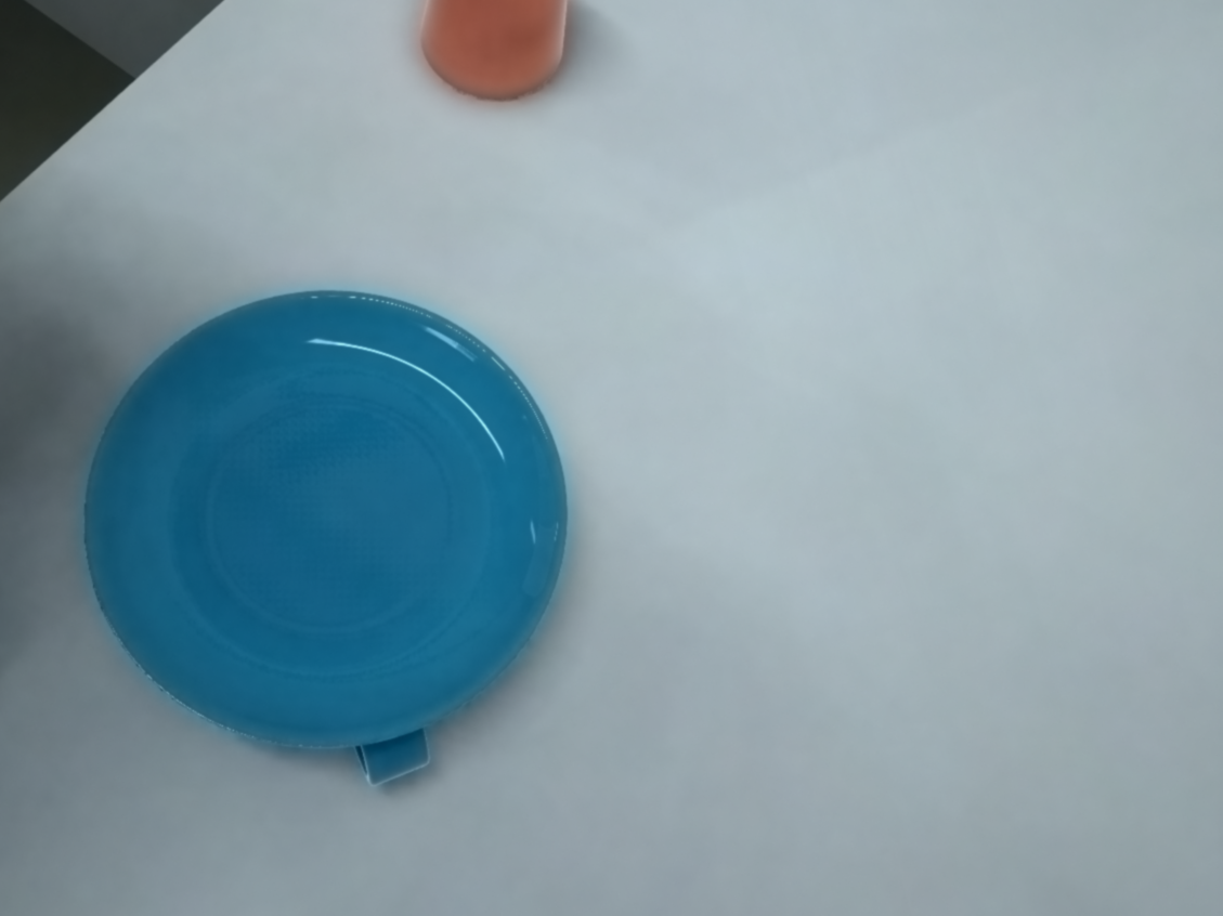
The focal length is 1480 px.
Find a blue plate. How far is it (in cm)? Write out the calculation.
Pixel: (234, 495)
Opposite edges: (83, 519), (567, 519)
Size in the image = 567 - 83 = 484 px
Actual size: about 9.8 cm
Depth = focal length * actual size / size in the image = 1480 * 9.8 / 484 = 30.0 cm
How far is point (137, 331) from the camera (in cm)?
36.8
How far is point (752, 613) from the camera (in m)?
0.355
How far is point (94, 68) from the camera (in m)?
1.177
